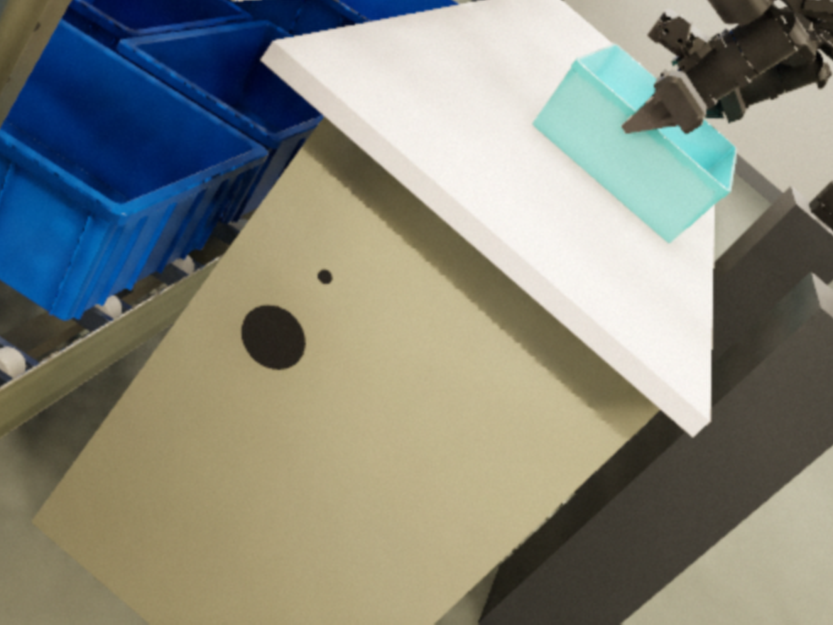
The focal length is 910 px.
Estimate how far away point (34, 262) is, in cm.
86.5
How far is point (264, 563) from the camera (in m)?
0.97
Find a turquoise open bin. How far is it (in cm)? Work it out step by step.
Position in the image: (668, 168)
Edges: (564, 75), (714, 205)
Span in pixels = √((714 − 564)² + (205 − 75)²) = 198 px
Real span ≈ 22.6 cm
Distance from the camera = focal length × real span / span in pixels = 910 × 22.6 / 198 = 103.9 cm
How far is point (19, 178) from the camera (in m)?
0.84
